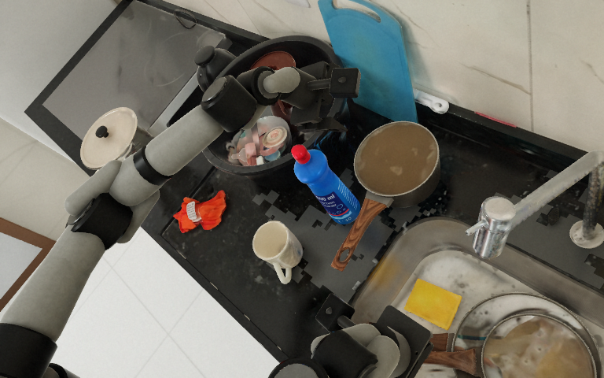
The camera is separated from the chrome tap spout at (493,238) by 50cm.
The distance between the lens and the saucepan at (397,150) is 94cm.
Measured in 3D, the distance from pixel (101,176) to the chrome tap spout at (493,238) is 56cm.
